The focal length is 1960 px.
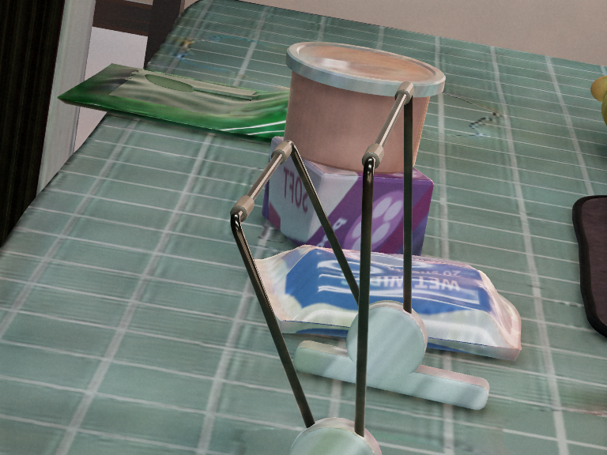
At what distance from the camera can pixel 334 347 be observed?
849mm

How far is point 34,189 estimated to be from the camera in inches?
89.47

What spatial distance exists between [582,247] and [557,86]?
487 millimetres

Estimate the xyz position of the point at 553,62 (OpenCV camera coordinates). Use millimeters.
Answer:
(213, -141, 1664)

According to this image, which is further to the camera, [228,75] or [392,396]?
[228,75]

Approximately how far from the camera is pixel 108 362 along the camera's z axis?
81.9 centimetres

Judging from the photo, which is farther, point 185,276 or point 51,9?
point 51,9

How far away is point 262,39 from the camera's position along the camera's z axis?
1.54m

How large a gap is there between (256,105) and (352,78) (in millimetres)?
283

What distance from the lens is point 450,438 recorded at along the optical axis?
802 millimetres

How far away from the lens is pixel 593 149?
136.4 centimetres

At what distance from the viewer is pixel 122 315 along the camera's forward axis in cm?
87.8

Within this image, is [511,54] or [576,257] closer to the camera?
[576,257]

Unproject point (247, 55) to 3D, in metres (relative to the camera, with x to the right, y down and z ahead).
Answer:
(-0.042, -0.130, 1.476)

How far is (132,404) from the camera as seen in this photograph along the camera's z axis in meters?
0.78

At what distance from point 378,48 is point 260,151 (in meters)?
0.41

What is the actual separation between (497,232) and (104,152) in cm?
23.3
